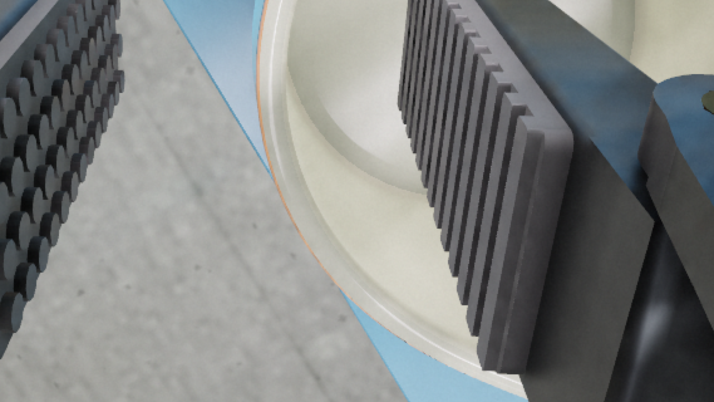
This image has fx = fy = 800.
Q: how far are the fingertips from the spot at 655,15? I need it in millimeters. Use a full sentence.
The gap from the gripper tips to the spot at 655,15 is around 130 millimetres.
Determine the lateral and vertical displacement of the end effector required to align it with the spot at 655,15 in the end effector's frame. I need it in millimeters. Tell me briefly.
Go 94 millimetres to the right and 26 millimetres down.
